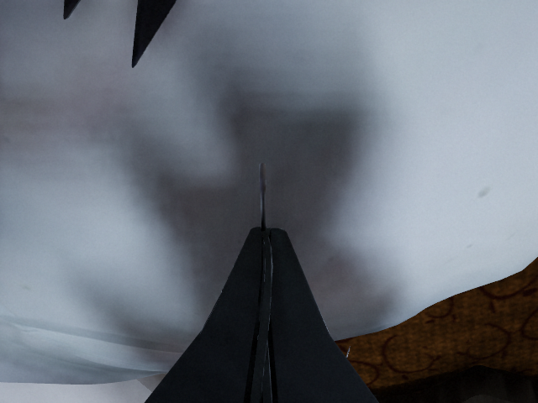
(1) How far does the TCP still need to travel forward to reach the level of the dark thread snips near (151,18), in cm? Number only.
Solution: 3.1
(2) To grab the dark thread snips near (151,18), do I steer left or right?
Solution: left
